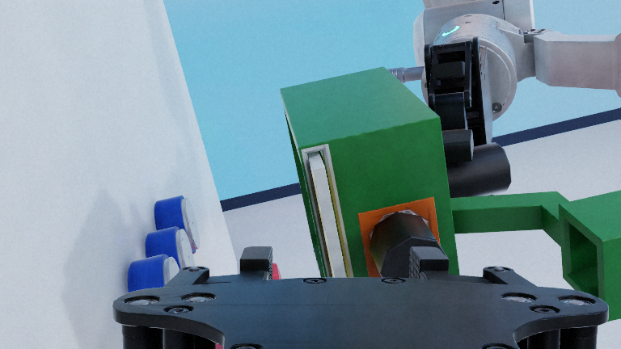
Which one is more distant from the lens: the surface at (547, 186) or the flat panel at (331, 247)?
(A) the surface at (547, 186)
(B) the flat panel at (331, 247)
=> A
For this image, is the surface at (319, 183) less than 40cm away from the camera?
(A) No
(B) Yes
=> B
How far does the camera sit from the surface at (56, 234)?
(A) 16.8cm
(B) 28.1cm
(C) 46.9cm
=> B
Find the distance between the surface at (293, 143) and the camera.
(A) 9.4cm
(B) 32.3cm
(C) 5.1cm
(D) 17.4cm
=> B
